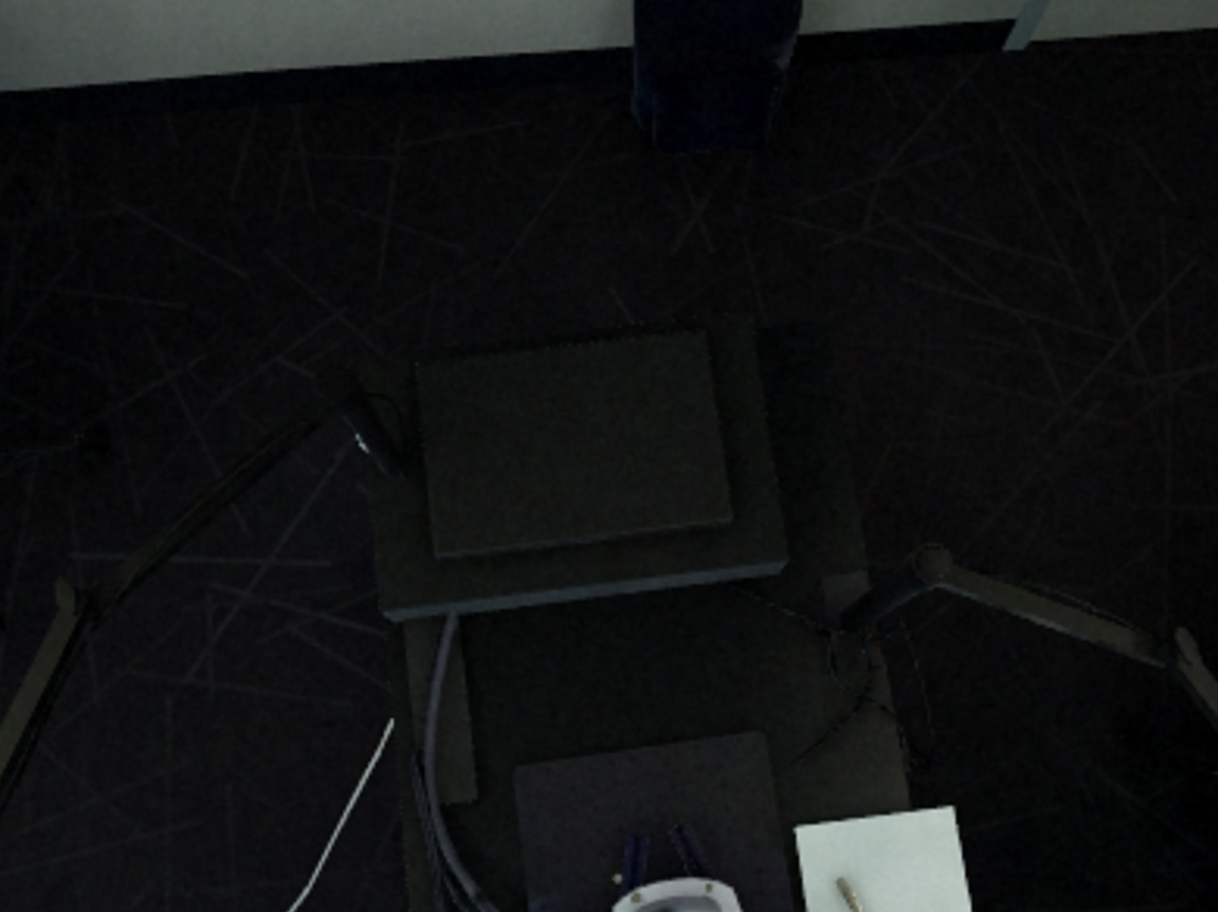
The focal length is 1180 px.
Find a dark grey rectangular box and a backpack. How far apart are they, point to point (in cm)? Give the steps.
Dark grey rectangular box: pixel (557, 420), depth ~ 138.6 cm
Backpack: pixel (676, 101), depth ~ 230.6 cm
Offset in the image plane ~ 74.0 cm
Depth offset = 230.6 - 138.6 = 92.0 cm
Total distance = sqrt(offset in the image plane**2 + depth offset**2) = sqrt(74.0**2 + 92.0**2) = 118.1 cm
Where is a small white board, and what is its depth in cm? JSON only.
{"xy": [901, 888], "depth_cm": 137.5}
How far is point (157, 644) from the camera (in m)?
2.32
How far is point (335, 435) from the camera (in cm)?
241.3
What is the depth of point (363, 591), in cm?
234.8
